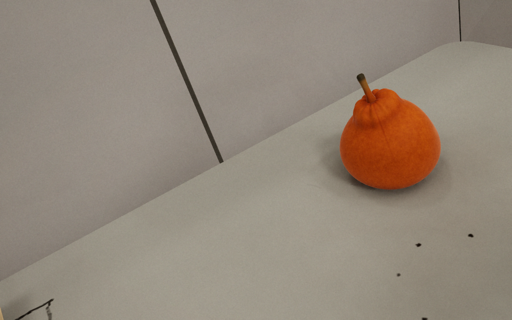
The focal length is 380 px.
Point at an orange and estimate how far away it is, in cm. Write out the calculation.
Position in the image: (378, 134)
Edge pixels: (348, 120), (433, 168)
Apparent span = sqrt((433 - 348)^2 + (168 - 120)^2) = 98 px
Real span: about 7.8 cm
Depth = focal length * real span / apparent span = 380 * 7.8 / 98 = 30.2 cm
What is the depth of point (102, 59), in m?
0.358
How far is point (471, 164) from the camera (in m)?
0.328
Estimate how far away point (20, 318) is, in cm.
33.2
